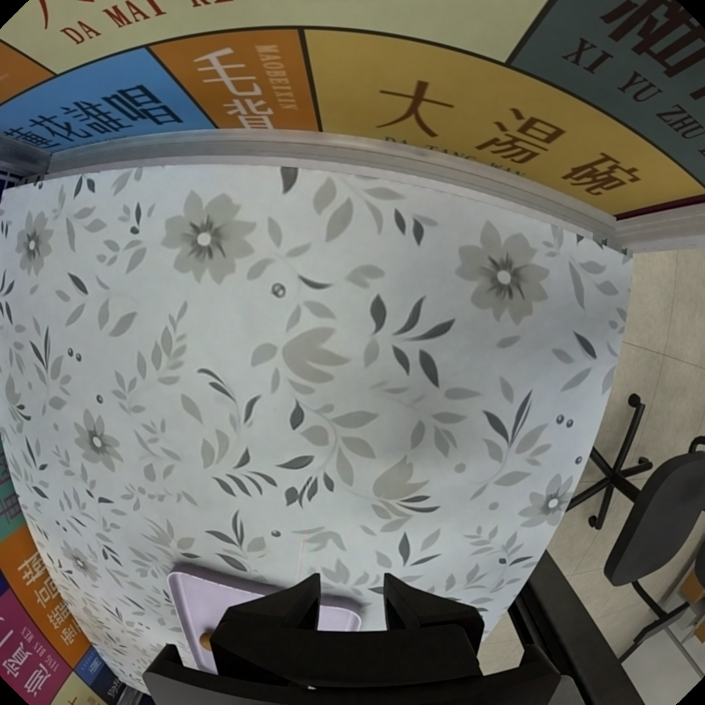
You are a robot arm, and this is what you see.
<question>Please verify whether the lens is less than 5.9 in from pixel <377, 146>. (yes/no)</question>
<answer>no</answer>
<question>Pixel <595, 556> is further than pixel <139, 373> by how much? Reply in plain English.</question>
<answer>The depth of pixel <595, 556> exceeds that of pixel <139, 373> by 36.6 in.</answer>
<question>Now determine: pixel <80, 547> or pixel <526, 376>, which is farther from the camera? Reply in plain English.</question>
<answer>Between pixel <80, 547> and pixel <526, 376>, the one lying at greater depth is pixel <80, 547>.</answer>
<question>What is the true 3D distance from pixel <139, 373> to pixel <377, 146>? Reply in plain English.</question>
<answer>Straight-line distance, pixel <139, 373> to pixel <377, 146>: 11.2 in.</answer>
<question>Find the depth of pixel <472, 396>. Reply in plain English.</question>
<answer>The distance between the camera and pixel <472, 396> comes out to 9.4 in.</answer>
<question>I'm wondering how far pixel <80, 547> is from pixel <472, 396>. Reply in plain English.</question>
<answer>Measured point to point, pixel <472, 396> and pixel <80, 547> are 20.3 in apart.</answer>
